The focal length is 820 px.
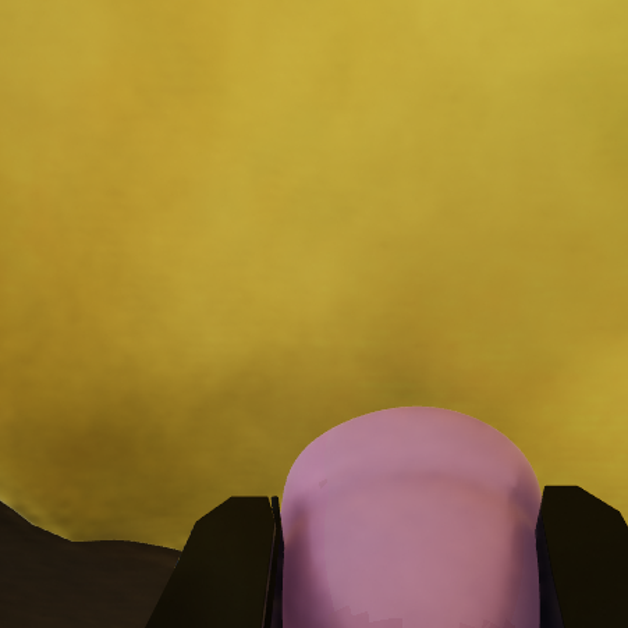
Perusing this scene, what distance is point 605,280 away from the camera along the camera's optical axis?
0.471ft

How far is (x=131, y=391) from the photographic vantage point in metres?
0.17

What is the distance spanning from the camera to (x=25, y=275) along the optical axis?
5.90 inches

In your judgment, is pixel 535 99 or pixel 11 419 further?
pixel 11 419

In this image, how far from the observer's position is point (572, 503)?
0.393 feet

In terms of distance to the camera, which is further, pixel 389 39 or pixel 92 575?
pixel 92 575

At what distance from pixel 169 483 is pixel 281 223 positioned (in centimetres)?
6.9

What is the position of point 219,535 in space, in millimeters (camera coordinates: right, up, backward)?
(-13, -30, -119)

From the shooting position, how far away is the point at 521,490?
12.6 cm

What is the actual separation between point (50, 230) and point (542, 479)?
4.37 inches

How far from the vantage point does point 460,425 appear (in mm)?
126

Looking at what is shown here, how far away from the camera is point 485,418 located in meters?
0.17

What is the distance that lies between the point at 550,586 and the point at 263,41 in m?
0.09

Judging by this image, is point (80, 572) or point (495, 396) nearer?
point (495, 396)

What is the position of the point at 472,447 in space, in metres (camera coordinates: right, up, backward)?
(0.024, -0.020, -0.124)

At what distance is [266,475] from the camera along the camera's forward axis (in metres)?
0.18
